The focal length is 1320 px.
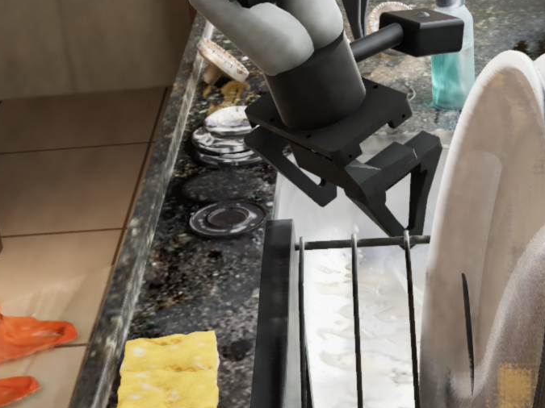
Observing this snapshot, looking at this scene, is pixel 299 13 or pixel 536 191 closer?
pixel 536 191

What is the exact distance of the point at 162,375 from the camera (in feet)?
3.146

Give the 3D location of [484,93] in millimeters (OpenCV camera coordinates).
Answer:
(96, -50, 600)

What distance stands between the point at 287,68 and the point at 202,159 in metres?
0.543

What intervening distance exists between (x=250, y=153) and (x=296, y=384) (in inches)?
28.70

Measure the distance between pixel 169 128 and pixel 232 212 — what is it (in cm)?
20.1

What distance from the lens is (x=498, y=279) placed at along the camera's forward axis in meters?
0.607

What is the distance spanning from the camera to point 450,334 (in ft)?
2.132

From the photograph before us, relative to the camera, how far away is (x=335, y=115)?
821mm

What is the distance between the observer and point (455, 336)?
0.647m

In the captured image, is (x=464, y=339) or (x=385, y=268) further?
(x=385, y=268)

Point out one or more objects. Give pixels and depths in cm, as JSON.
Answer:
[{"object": "black dish rack", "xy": [275, 367], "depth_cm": 56.4}, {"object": "yellow sponge", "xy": [175, 381], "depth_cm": 95.0}, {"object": "dark round disc", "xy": [228, 221], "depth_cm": 120.9}, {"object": "white plates", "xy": [514, 153], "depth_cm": 59.5}]

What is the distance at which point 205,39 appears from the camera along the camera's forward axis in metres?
1.530

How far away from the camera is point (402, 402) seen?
116.1 centimetres

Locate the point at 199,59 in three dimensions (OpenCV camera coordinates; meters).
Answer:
(-0.090, -0.177, 1.607)

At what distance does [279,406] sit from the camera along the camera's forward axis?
538 mm

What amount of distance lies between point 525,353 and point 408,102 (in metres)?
0.297

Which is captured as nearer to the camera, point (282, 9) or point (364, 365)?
point (282, 9)
